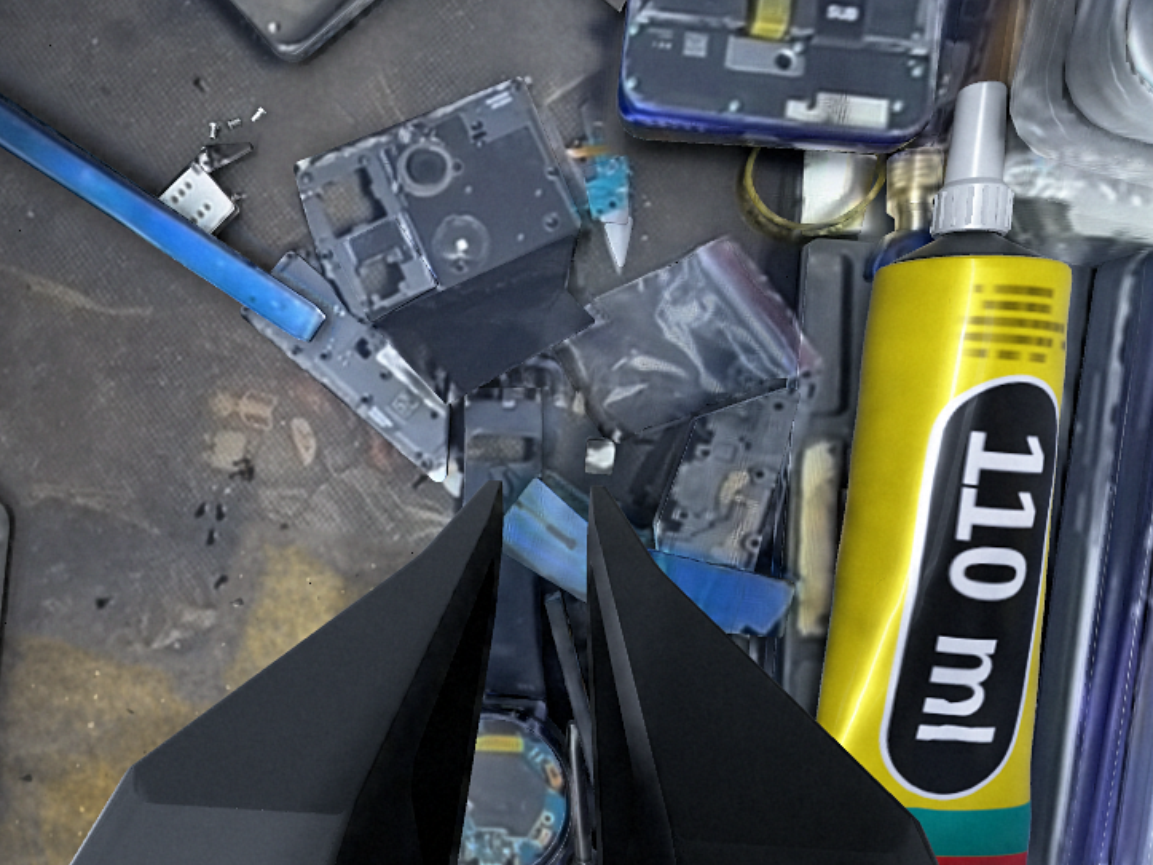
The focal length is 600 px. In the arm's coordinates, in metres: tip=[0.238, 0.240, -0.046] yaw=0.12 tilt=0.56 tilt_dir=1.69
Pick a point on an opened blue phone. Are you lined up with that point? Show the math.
Opened blue phone: at (759, 34)
Where the gripper would land: (549, 479)
Offset right in the picture ≈ 0.044 m
Offset up in the picture ≈ 0.106 m
Picture right, in the arm's axes = (cos(yaw), sin(yaw)) = (cos(0.12), sin(0.12)) = (0.993, 0.120)
Picture up, in the arm's axes = (-sin(yaw), cos(yaw)) = (-0.120, 0.993)
Move = offset right * picture right + offset up * picture up = 0.044 * (0.993, 0.120) + 0.106 * (-0.120, 0.993) = (0.031, 0.111) m
New position = tip + move = (0.238, 0.240) + (0.031, 0.111) = (0.269, 0.351) m
Distance to move = sqrt(0.031^2 + 0.111^2) = 0.115 m
Lined up (within 0.02 m)? 0.115 >= 0.02, so no
